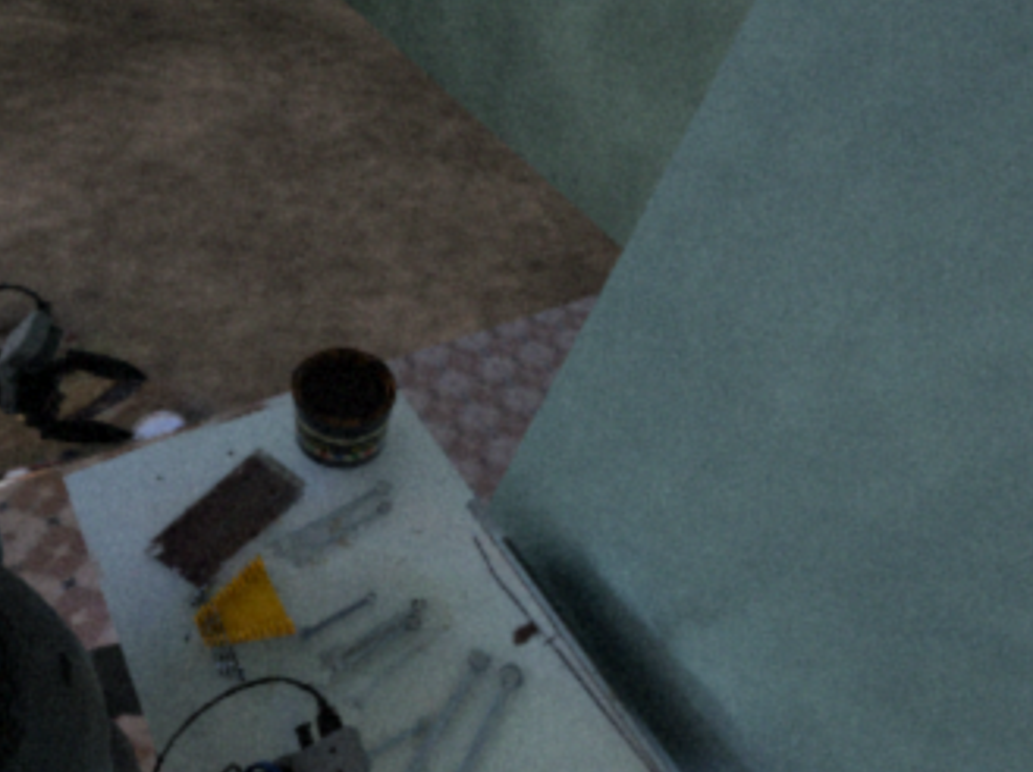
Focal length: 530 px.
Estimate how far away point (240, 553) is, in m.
0.73
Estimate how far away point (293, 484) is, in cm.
81.0
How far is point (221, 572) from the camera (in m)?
0.71
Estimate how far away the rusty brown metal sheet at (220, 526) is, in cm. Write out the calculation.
Physical size ≈ 19.0 cm
Endpoints: (176, 570), (276, 471)
Size in pixels = √((276 − 176)² + (570 − 471)²) = 141 px
Distance = focal length × physical size / size in pixels = 530 × 19.0 / 141 = 71.4 cm
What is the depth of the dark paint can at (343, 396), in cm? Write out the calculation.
Physical size ≈ 19.1 cm
Endpoints: (343, 348), (343, 470)
Size in pixels = 470 − 348 = 122 px
Distance = focal length × physical size / size in pixels = 530 × 19.1 / 122 = 83.0 cm
